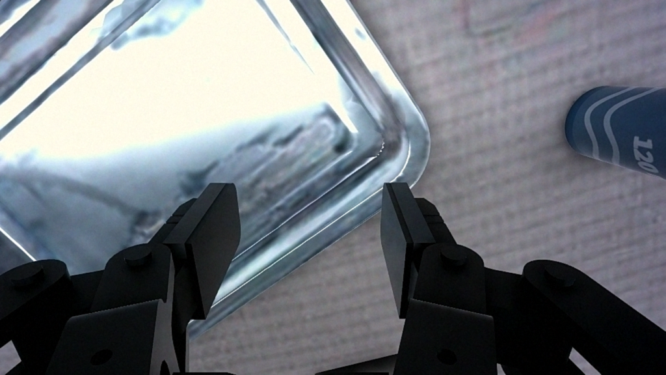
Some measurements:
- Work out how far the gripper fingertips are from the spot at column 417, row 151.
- The gap is 9.7 centimetres.
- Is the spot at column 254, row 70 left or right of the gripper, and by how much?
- Close to 3.4 centimetres left.
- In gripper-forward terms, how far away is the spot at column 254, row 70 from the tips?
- 10.1 centimetres from the fingertips.
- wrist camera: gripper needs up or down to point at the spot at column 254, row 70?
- It's up.
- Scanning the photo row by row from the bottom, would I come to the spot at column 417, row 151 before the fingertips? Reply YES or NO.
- NO.
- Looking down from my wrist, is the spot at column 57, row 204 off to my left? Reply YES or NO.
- YES
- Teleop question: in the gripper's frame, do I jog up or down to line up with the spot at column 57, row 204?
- Move the gripper down.
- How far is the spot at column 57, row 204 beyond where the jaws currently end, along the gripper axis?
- 8.7 centimetres along the approach axis.
